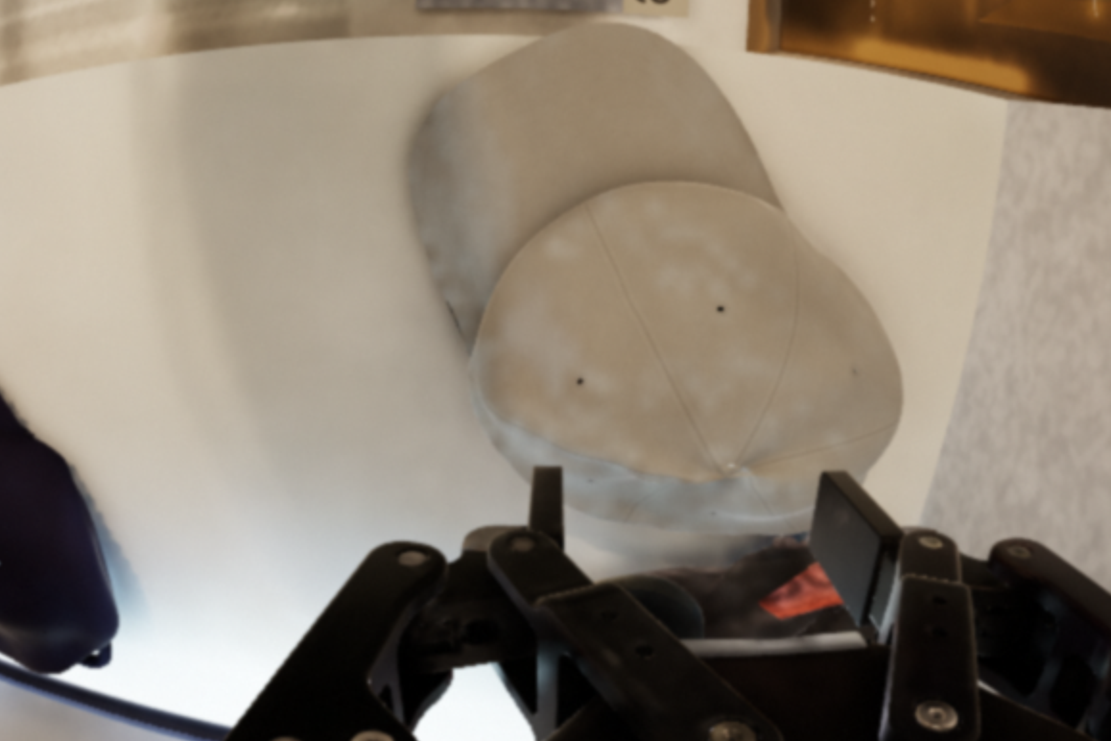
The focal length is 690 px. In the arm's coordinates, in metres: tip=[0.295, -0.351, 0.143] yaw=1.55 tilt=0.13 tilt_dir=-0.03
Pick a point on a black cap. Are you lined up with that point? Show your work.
Black cap: at (14, 515)
Spot straight below the gripper: (655, 372)
Offset right in the image ~ -0.368 m
Offset up in the image ~ -0.129 m
Image right, in the arm's axes = (cos(yaw), sin(yaw)) = (cos(1.55), sin(1.55)) = (0.021, 1.000)
Image up, in the arm's axes = (-sin(yaw), cos(yaw)) = (-1.000, 0.021)
Move = offset right * image right + offset up * image up = -0.368 * (0.021, 1.000) + (-0.129) * (-1.000, 0.021) = (0.121, -0.371) m
New position = tip + move = (0.295, -0.351) + (0.121, -0.371) = (0.416, -0.722) m
Distance to move = sqrt(0.121**2 + (-0.371)**2) = 0.390 m
Lined up (within 0.02 m)? 0.390 >= 0.02, so no
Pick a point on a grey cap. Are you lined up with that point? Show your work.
Grey cap: at (565, 148)
Spot straight below the gripper: (655, 372)
Offset right in the image ~ -0.037 m
Offset up in the image ~ 0.072 m
Image right, in the arm's axes = (cos(yaw), sin(yaw)) = (cos(1.55), sin(1.55)) = (0.021, 1.000)
Image up, in the arm's axes = (-sin(yaw), cos(yaw)) = (-1.000, 0.021)
Move = offset right * image right + offset up * image up = -0.037 * (0.021, 1.000) + 0.072 * (-1.000, 0.021) = (-0.073, -0.035) m
New position = tip + move = (0.295, -0.351) + (-0.073, -0.035) = (0.222, -0.386) m
Distance to move = sqrt((-0.073)**2 + (-0.035)**2) = 0.081 m
Lined up (within 0.02 m)? 0.081 >= 0.02, so no
